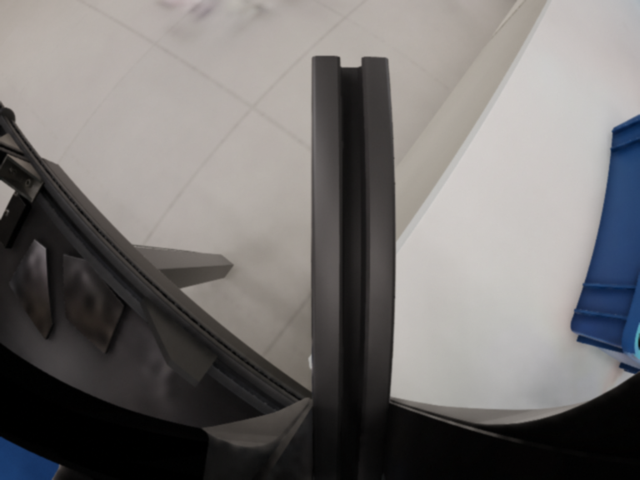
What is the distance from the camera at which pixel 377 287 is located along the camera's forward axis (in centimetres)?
7.4

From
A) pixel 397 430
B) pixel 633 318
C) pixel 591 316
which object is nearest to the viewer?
pixel 397 430

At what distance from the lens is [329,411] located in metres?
0.074

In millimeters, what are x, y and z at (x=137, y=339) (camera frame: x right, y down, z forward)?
(-131, 72, 204)

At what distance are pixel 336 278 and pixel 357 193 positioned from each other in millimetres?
22

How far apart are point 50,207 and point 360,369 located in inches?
9.37

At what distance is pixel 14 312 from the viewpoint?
19.5 centimetres

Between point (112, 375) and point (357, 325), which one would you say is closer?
point (357, 325)

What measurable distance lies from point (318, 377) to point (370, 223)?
3.8 cm

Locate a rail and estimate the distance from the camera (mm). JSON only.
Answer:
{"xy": [339, 350], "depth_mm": 74}

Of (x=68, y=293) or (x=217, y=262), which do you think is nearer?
(x=68, y=293)

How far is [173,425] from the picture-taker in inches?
0.56

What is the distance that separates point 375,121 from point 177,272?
1.541 feet

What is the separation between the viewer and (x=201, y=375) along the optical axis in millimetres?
150

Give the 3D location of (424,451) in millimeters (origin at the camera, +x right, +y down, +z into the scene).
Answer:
(19, 38, 49)

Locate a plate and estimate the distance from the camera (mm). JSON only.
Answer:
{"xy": [35, 301], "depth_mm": 194}

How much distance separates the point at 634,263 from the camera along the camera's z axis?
190 mm

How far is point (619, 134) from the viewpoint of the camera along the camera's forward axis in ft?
0.826

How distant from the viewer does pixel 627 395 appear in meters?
0.014
